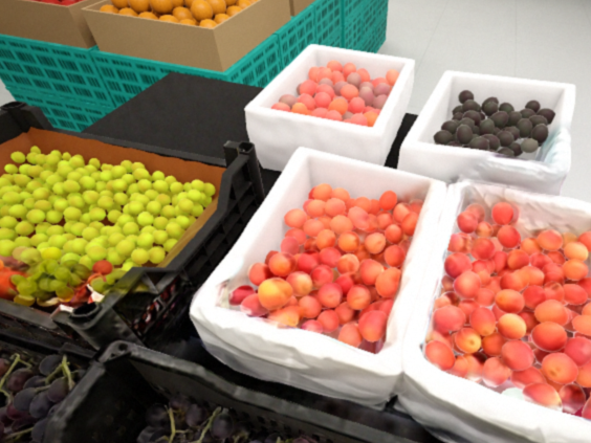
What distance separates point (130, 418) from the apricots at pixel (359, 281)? Close to 0.341 m.
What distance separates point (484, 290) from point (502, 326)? Close to 0.071 m.
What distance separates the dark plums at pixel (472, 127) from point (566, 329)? Close to 0.455 m.
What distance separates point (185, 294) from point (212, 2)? Close to 1.100 m.
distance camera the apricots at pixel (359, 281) It's roughly 0.558 m from the lens.
